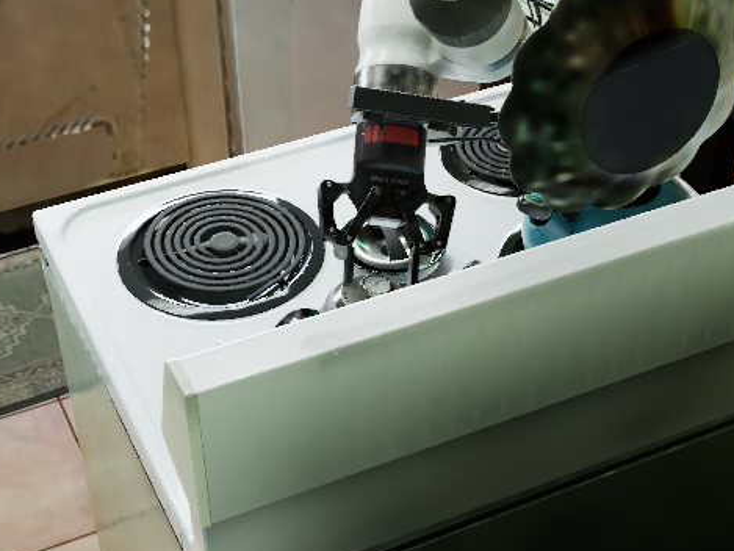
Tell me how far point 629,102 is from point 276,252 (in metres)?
0.75

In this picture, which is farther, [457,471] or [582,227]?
[582,227]

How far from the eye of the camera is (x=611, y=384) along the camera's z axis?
1384mm

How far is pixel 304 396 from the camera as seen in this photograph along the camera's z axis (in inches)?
46.93

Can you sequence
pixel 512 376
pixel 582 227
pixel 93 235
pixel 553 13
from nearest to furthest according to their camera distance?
pixel 553 13 → pixel 512 376 → pixel 582 227 → pixel 93 235

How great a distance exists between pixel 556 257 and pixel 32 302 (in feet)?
6.24

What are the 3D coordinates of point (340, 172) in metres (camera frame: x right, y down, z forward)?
(-0.034, -0.130, 1.793)

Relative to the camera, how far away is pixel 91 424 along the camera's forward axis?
1734mm

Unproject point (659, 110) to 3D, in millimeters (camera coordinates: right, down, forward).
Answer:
(218, -123, 1058)

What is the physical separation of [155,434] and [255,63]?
174.7cm

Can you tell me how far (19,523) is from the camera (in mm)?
2501

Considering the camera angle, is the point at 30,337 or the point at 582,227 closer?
the point at 582,227

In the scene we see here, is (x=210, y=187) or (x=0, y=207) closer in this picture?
(x=210, y=187)

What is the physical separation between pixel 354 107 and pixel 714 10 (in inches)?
16.32

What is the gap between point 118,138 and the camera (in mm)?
3015

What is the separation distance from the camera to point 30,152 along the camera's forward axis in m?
2.94

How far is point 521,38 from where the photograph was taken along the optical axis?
4.715 ft

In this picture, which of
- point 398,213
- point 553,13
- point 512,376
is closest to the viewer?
point 553,13

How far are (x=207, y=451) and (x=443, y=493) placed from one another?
0.29 metres

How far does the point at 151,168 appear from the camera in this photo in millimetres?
3097

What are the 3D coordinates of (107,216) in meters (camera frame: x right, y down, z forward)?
(-0.319, -0.072, 1.726)

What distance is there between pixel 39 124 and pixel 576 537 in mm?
1786

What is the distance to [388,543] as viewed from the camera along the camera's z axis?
1375 mm
